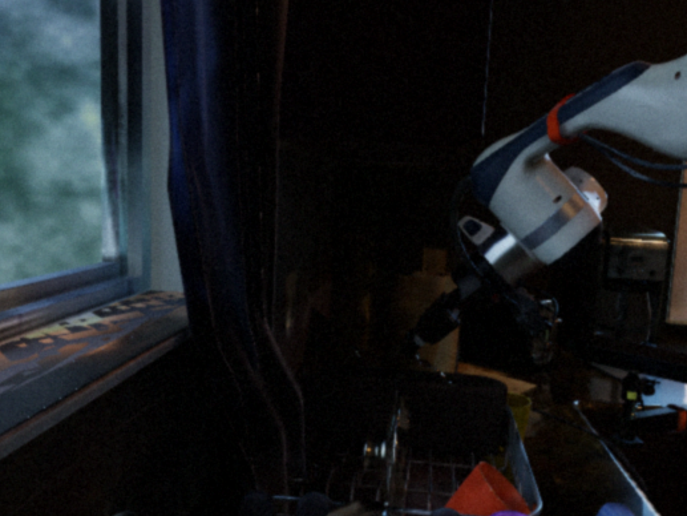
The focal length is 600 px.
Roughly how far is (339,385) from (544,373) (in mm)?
783

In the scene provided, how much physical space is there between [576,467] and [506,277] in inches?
14.84

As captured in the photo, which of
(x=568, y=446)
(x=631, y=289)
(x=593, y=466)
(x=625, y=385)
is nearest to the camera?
(x=625, y=385)

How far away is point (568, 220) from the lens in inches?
27.53

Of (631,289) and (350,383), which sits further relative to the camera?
(631,289)

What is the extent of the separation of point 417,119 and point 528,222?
35.4 centimetres

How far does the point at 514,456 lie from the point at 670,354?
0.837ft

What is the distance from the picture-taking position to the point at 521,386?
52.90 inches

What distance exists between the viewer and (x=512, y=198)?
0.716m

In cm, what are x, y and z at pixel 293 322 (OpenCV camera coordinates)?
(-10.9, 14.0, 130.1)

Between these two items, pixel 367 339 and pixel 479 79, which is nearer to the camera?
pixel 479 79

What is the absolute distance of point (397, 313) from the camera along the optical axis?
1.068 m

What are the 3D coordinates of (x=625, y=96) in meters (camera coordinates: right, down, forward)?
(0.279, -0.160, 0.577)

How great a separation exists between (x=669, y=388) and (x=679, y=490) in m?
0.224

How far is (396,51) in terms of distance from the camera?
99.1 centimetres

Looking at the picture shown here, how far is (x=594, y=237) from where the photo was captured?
708 mm

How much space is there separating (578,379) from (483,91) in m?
0.797

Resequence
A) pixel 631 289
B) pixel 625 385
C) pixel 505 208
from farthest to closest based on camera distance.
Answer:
pixel 631 289 > pixel 625 385 > pixel 505 208

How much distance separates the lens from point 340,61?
1.003 metres

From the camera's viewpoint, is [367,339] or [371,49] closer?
[371,49]

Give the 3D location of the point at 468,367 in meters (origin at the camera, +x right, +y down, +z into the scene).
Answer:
(0.316, 0.277, 1.494)

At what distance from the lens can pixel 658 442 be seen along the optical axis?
50.02 inches

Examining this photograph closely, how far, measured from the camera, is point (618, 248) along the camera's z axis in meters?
1.633
